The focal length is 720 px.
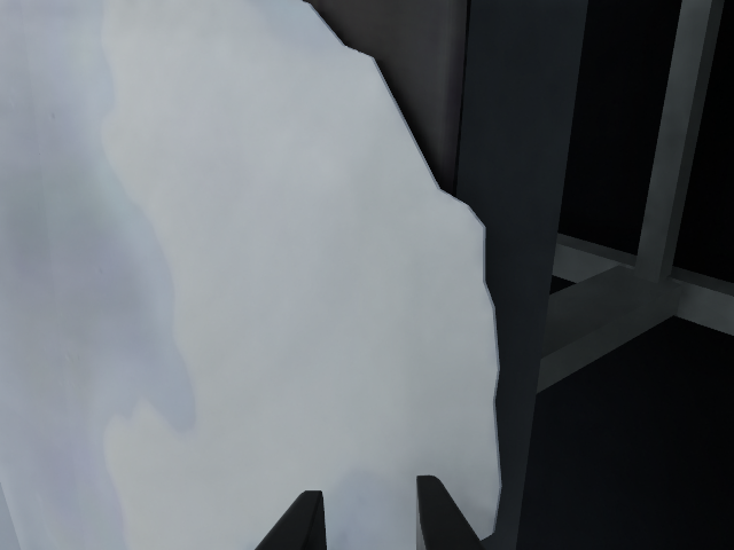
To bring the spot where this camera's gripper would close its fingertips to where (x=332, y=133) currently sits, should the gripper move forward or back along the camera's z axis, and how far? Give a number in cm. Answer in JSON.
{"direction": "forward", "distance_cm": 2.0}

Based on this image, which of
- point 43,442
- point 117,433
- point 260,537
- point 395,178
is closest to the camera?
point 395,178

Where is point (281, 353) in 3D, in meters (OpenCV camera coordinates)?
(-0.019, 0.017, 0.157)

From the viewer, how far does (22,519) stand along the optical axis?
353 millimetres

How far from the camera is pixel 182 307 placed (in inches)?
7.38

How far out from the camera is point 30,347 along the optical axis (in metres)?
0.287

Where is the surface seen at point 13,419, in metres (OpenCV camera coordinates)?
(-0.157, 0.064, 0.320)

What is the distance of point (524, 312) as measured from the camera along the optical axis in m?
0.153

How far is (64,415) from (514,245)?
0.211 metres

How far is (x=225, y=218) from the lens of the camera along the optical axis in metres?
0.162

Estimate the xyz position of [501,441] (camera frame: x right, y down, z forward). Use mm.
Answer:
(30, 38, 163)

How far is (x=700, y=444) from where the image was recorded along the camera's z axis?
89.6 cm

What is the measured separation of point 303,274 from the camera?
0.144 metres

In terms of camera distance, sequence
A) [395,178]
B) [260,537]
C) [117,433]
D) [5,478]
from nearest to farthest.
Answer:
[395,178], [260,537], [117,433], [5,478]

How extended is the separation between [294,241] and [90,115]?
0.096 m

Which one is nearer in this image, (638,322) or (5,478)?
(5,478)

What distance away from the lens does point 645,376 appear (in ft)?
3.055

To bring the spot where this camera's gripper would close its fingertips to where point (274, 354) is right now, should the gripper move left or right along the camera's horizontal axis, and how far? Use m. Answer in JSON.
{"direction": "left", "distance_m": 0.021}

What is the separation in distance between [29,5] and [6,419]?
192 millimetres

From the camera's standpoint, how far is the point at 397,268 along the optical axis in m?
0.124

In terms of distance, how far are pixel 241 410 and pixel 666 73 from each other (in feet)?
2.593

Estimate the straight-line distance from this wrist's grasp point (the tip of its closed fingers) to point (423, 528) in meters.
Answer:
0.026

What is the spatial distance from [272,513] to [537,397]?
94.4cm

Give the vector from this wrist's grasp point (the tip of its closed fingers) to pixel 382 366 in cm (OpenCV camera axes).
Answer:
(0.2, -2.0, 2.3)

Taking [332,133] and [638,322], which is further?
[638,322]

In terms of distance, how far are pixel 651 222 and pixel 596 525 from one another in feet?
1.576
